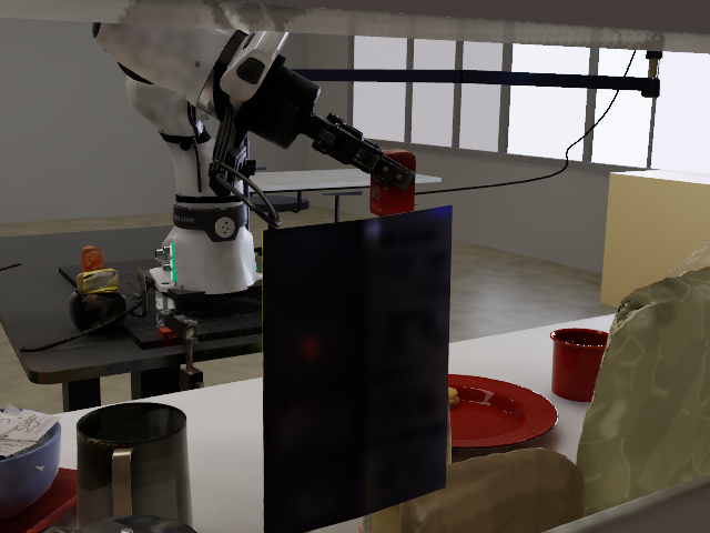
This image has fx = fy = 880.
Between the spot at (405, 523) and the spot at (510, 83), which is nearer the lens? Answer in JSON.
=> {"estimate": "spot at (405, 523)"}
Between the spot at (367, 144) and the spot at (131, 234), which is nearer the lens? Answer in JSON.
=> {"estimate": "spot at (367, 144)"}
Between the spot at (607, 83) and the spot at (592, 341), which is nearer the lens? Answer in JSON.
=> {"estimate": "spot at (592, 341)"}
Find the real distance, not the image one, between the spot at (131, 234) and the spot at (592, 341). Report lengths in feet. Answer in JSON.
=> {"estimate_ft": 4.7}
